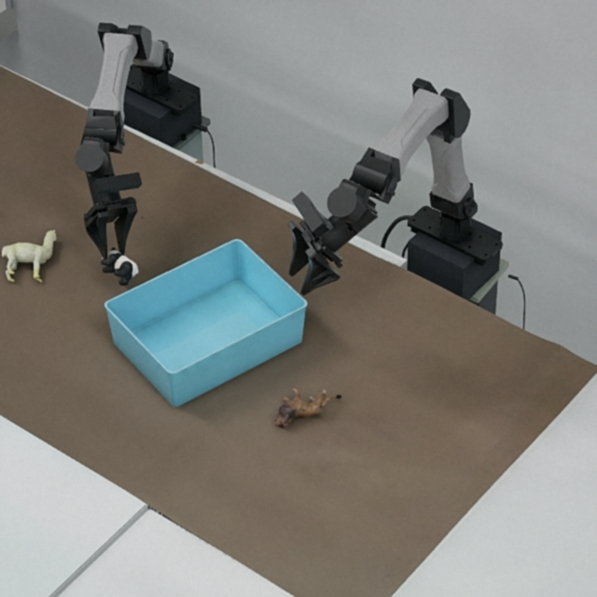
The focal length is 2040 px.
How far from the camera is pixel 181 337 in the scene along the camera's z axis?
401.5 centimetres

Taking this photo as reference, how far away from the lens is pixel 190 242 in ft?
13.862

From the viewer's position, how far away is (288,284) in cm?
397.5

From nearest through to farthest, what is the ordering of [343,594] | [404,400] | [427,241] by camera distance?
1. [343,594]
2. [404,400]
3. [427,241]

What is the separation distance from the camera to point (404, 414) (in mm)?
3864

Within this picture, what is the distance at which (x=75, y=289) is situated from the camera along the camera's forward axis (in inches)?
162.36

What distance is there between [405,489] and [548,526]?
26.8cm

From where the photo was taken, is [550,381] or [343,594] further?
[550,381]

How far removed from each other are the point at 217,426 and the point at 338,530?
339mm

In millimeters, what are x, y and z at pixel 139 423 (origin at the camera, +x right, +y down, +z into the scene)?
(-301, 237, 3853)

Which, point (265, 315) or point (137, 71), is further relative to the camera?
point (137, 71)

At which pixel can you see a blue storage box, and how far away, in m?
(228, 315), 4.058 m

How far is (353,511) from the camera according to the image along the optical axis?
3691mm

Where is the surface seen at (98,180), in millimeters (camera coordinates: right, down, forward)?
(-389, -229, 3965)

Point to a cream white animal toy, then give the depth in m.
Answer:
[32,250], 4.149 m

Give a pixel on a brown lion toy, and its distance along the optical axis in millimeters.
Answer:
(318, 403), 3844 millimeters

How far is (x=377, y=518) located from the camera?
3.679m

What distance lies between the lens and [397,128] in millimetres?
3794

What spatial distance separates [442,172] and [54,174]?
0.886m

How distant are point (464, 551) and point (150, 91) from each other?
57.08 inches
